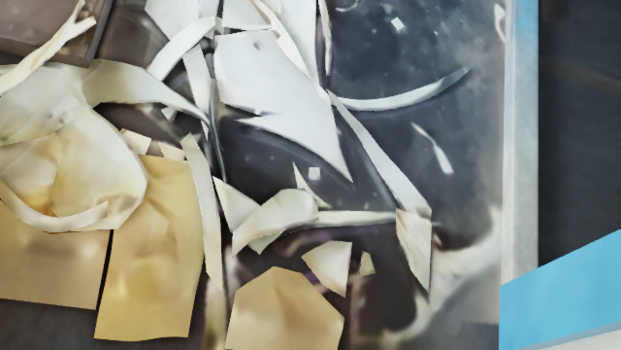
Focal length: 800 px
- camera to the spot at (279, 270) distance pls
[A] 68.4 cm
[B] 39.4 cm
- A
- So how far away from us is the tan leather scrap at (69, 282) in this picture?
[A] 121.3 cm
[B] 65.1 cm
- B
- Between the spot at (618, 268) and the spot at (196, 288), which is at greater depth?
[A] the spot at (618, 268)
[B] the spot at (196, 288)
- B
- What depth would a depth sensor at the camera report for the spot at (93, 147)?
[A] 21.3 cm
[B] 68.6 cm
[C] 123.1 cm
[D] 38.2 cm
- B
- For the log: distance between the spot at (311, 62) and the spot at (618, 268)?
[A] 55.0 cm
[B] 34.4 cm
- B
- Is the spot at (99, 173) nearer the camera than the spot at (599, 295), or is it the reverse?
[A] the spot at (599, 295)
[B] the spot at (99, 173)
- A
